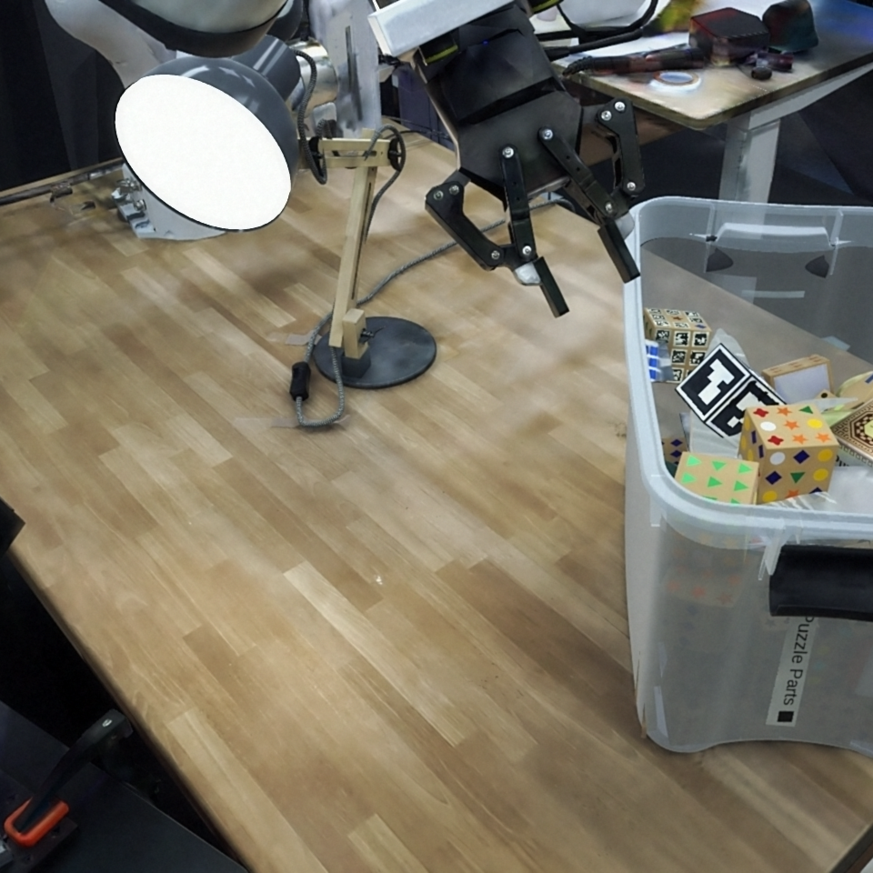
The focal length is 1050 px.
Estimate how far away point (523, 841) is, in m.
0.79
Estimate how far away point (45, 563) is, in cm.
100.5
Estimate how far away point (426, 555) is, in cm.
102.4
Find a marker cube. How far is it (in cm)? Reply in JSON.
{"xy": [703, 393], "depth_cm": 87.7}
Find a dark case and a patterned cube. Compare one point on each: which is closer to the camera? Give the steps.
Dark case: at (729, 43), depth ≈ 186.3 cm
Patterned cube: at (806, 458), depth ≈ 78.4 cm
Compare the depths: 78.4 < 186.3
Closer to the camera: patterned cube
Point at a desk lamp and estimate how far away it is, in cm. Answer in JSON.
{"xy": [212, 112], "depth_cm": 88.1}
